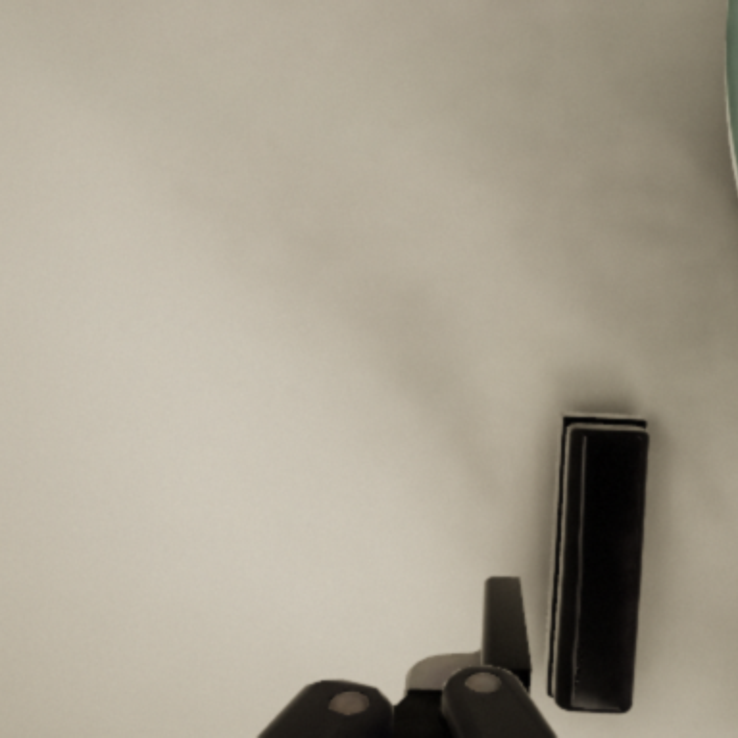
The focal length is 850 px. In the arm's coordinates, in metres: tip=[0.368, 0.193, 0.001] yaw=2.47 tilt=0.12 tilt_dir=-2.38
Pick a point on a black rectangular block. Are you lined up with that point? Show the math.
Black rectangular block: at (602, 510)
Where the gripper would land: (611, 584)
Error right in the picture: about -0.002 m
Error up in the picture: about 0.016 m
Picture right, in the arm's axes = (cos(yaw), sin(yaw)) = (cos(2.47), sin(2.47)) = (-0.783, 0.622)
Picture up, in the arm's axes = (-sin(yaw), cos(yaw)) = (-0.622, -0.783)
Move = error right * picture right + error up * picture up = -0.002 * (-0.783, 0.622) + 0.016 * (-0.622, -0.783) = (-0.008, -0.014) m
New position = tip + move = (0.368, 0.193) + (-0.008, -0.014) = (0.360, 0.179) m
Length of the move = sqrt((-0.008)^2 + (-0.014)^2) = 0.016 m
Lined up (within 0.02 m)? 0.016 < 0.02, so yes
